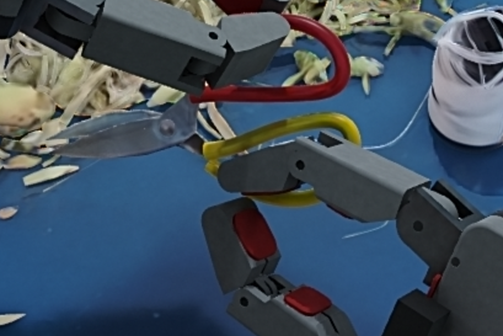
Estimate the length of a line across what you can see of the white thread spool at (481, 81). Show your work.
True size: about 11.4 cm
Opposite edges: (476, 152), (488, 6)
Apparent size = sqrt((488 - 476)^2 + (152 - 6)^2) = 146 px
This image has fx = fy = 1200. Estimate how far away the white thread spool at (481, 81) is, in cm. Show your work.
Depth = focal length * true size / apparent size = 1200 * 11.4 / 146 = 93.7 cm
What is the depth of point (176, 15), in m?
0.670
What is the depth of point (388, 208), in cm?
65.0
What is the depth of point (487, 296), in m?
0.620
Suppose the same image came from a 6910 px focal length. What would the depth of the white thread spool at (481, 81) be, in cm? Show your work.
Depth = focal length * true size / apparent size = 6910 * 11.4 / 146 = 539.5 cm
